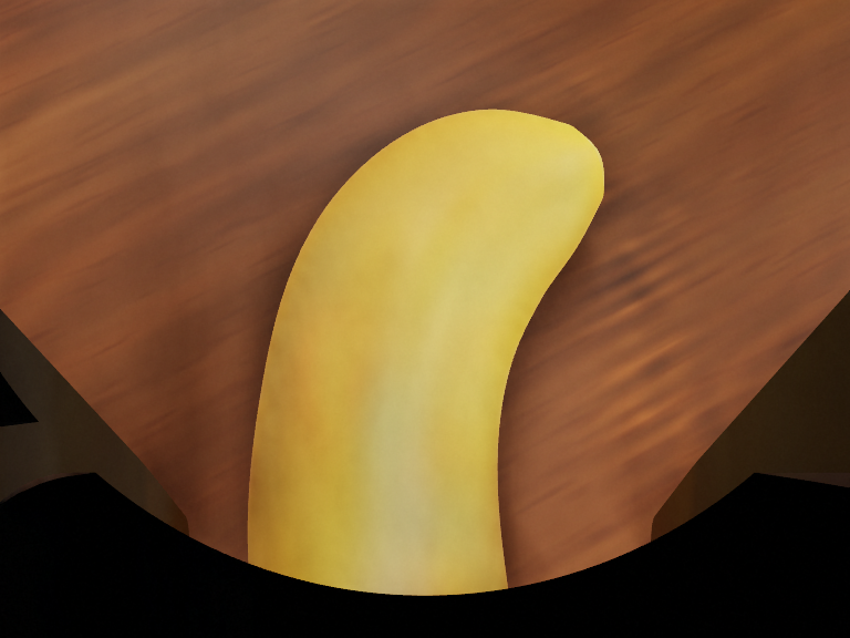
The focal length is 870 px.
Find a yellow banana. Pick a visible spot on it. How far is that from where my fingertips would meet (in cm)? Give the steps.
Where the fingertips would meet: at (419, 558), depth ≈ 10.4 cm
Yellow banana: at (373, 408), depth ≈ 9.1 cm
Ahead = object depth - fingertip depth = 9.1 - 10.4 = -1.3 cm
Right of the fingertips ≈ -0.5 cm
Down from the fingertips ≈ -1.9 cm
Distance = √(ahead² + right² + down²) = √((-1.3)² + (-0.5)² + (-1.9)²) = 2.4 cm
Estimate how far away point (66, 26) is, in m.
0.135
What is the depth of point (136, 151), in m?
0.130
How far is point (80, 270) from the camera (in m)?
0.125
